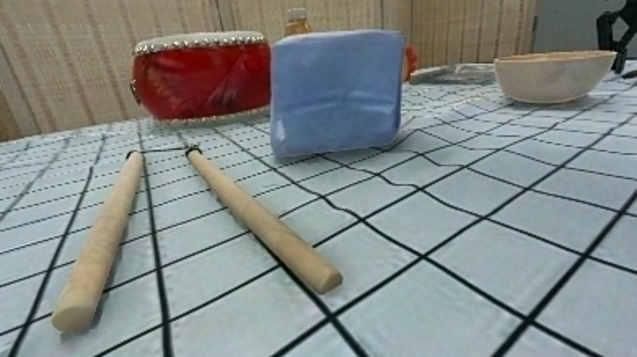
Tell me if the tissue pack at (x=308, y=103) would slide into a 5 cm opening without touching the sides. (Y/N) N
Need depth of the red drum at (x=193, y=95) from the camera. 38.8 cm
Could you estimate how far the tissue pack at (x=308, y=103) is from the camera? 23.0 cm
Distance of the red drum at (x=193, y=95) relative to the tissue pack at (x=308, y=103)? 23.3 cm
